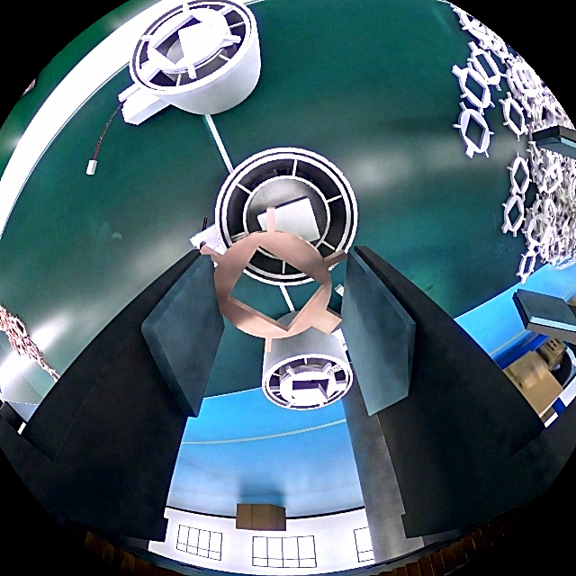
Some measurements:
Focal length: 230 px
1. The pink ring at (236, 312) is it farther from camera than the white ring at (468, 152)? Yes or no?
no
2. Work out how far the spot at (74, 197) is from the camera's viewpoint. Tell me briefly.
Depth: 12.0 centimeters.
3. Let me know the depth of the spot at (313, 146). Answer in a sentence.
It's about 12.1 centimeters away.
4. Distance, the spot at (339, 291) to the pink ring at (236, 312)? Tell me briefly.
Just about 7.2 centimeters.
5. Distance of the spot at (317, 97) relative to the white ring at (468, 152)? Tell me briefly.
About 12.3 centimeters apart.
6. Given the spot at (235, 414) and the spot at (317, 97), return the one farther from the camera. Tell me briefly.
The spot at (235, 414).
7. Work out how far the spot at (187, 238) is from the camera's viewpoint. Tell me briefly.
About 14.6 centimeters from the camera.
